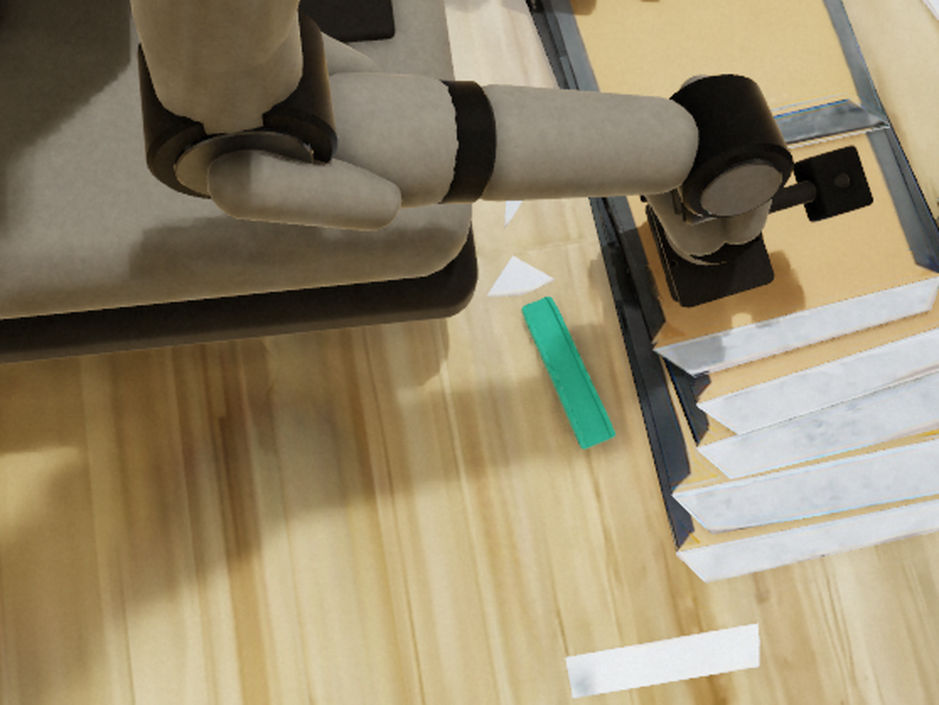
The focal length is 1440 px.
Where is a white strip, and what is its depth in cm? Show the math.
Location: (744, 655)
Endpoints: (570, 678), (758, 644)
Size in pixels = sqrt((758 - 570)^2 + (678 - 644)^2) = 191 px
Actual size ≈ 13.2 cm
Distance = focal length * actual size / size in pixels = 1440 * 13.2 / 191 = 99.5 cm
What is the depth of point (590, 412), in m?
1.024
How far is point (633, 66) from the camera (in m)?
1.108
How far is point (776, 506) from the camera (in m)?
1.010
